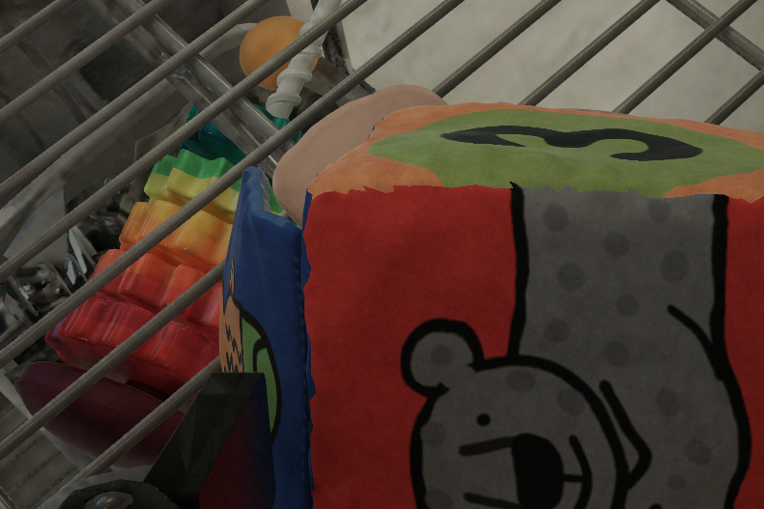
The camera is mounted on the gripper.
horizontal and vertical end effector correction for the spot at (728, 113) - Right 2 inches, up 1 inch.
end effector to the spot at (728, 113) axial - 5 inches.
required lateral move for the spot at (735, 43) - Right.
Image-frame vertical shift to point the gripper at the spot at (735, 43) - Up.
